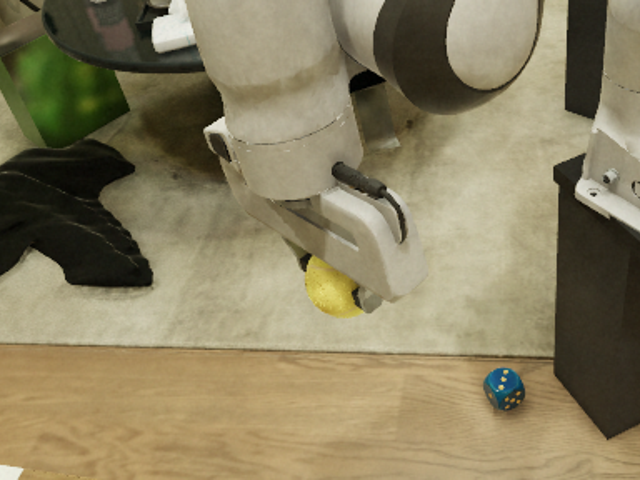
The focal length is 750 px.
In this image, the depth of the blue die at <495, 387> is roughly one hundred fifteen centimetres.
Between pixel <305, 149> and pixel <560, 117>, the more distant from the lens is pixel <560, 117>.
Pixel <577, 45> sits one hundred fifty-eight centimetres from the camera.
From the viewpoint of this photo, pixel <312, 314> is one hundred forty centimetres away.
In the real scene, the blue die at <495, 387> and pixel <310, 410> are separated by thirty-one centimetres, point to point.
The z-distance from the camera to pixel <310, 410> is one hundred twenty-five centimetres.
